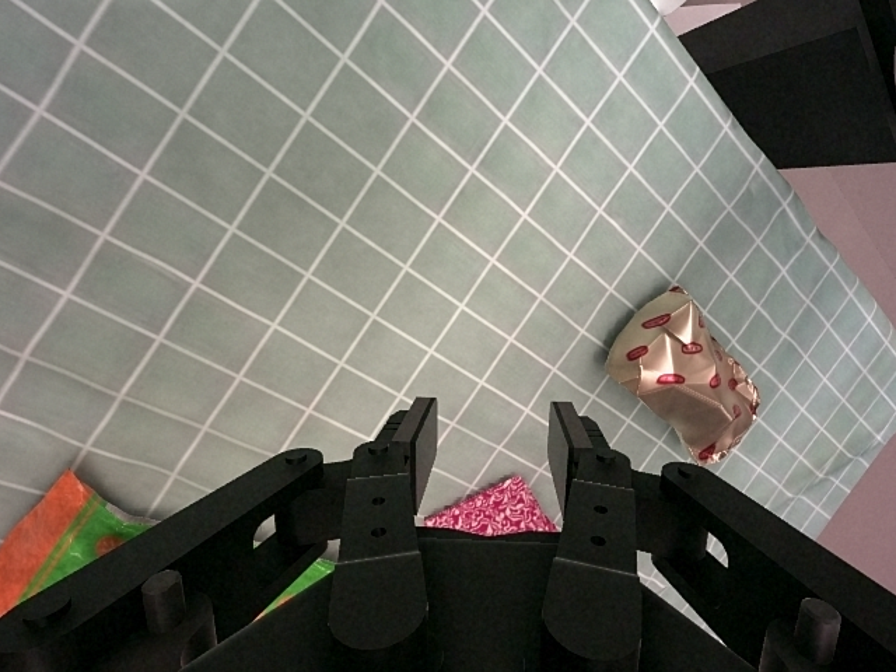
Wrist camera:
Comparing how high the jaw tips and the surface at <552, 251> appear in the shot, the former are lower.
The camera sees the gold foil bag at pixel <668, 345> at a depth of 13 in.
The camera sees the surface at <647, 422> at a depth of 16 in.
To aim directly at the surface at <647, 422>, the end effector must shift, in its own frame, down.
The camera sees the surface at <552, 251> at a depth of 13 in.
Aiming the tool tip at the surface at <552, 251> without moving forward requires 2 in right and 2 in up.
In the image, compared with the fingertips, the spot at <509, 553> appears lower.
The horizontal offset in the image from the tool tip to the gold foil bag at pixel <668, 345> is 5 in right.
